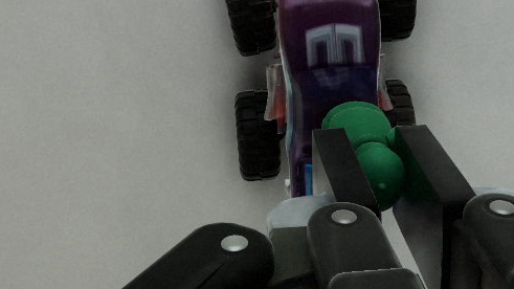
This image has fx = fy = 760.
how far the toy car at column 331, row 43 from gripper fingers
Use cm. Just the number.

3.6

